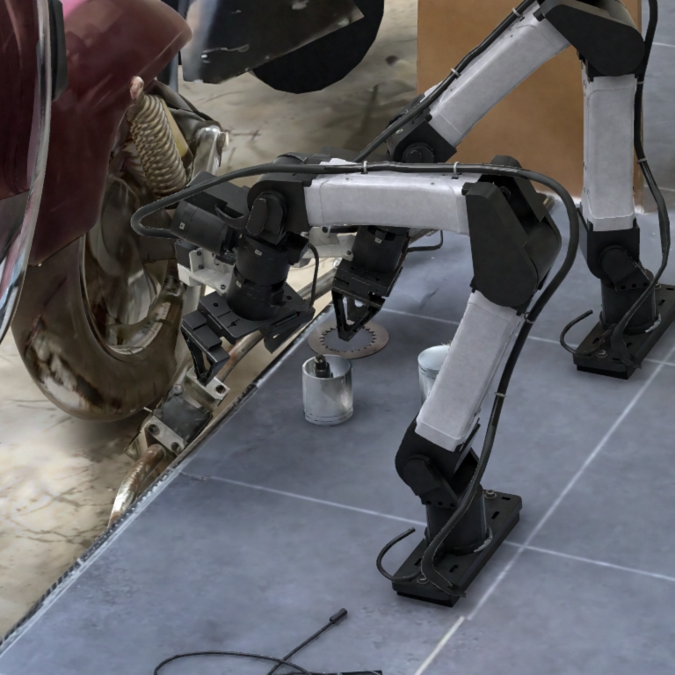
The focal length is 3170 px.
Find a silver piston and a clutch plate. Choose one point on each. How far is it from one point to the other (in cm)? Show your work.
Silver piston: pixel (332, 401), depth: about 361.0 cm
Clutch plate: pixel (376, 331), depth: about 380.6 cm
Offset across the image: about 9.9 cm
Depth offset = 380.6 - 361.0 = 19.6 cm
Straight-line distance = sqrt(offset across the image^2 + depth offset^2) = sqrt(9.9^2 + 19.6^2) = 22.0 cm
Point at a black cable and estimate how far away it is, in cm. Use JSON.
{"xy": [333, 619], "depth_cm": 327.8}
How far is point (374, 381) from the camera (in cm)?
370.7
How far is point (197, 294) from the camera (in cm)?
407.9
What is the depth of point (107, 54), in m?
3.764
